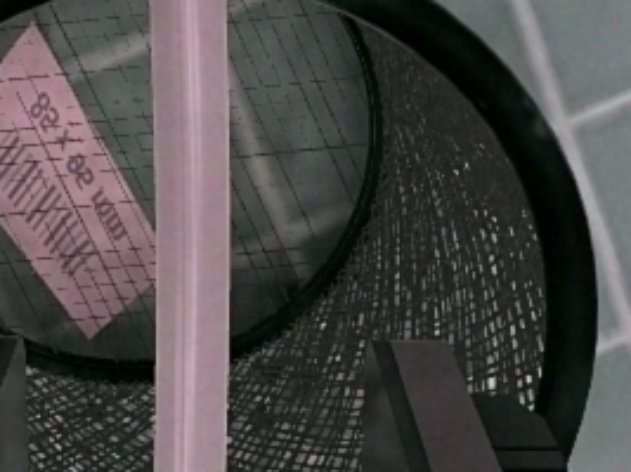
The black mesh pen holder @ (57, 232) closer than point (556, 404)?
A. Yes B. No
B. No
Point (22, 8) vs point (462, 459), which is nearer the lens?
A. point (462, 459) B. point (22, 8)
A. point (462, 459)
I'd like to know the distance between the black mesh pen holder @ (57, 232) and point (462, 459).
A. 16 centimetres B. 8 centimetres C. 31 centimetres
A. 16 centimetres
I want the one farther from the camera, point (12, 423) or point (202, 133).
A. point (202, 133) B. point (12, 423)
A. point (202, 133)
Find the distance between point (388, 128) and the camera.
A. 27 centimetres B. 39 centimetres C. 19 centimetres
A. 27 centimetres
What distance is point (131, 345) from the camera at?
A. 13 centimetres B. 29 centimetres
B. 29 centimetres
